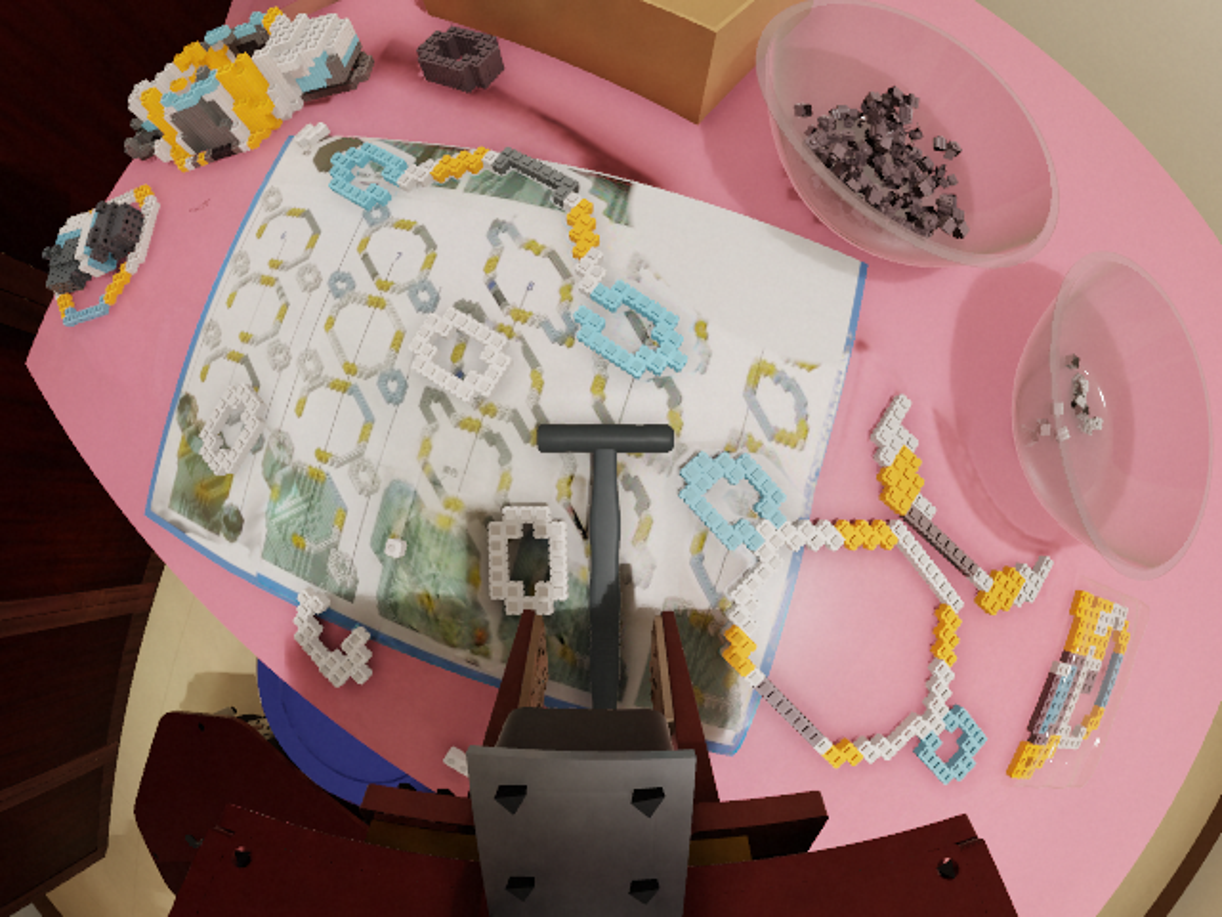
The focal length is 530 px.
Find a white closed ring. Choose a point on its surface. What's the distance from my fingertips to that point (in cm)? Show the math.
Where the fingertips would meet: pixel (598, 643), depth ≈ 14.9 cm
White closed ring: pixel (430, 371), depth ≈ 19.3 cm
Ahead = object depth - fingertip depth = 19.3 - 14.9 = 4.4 cm
Right of the fingertips ≈ -6.5 cm
Down from the fingertips ≈ -8.7 cm
Total distance = √(ahead² + right² + down²) = √(4.4² + (-6.5)² + (-8.7)²) = 11.7 cm
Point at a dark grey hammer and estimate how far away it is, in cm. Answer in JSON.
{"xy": [558, 438], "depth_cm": 18.7}
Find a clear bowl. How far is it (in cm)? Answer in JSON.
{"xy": [1148, 472], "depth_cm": 17.0}
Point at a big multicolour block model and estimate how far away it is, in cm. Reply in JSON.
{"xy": [268, 52], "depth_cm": 17.1}
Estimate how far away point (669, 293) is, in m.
0.203
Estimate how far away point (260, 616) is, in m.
0.195
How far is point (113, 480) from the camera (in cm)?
20.2
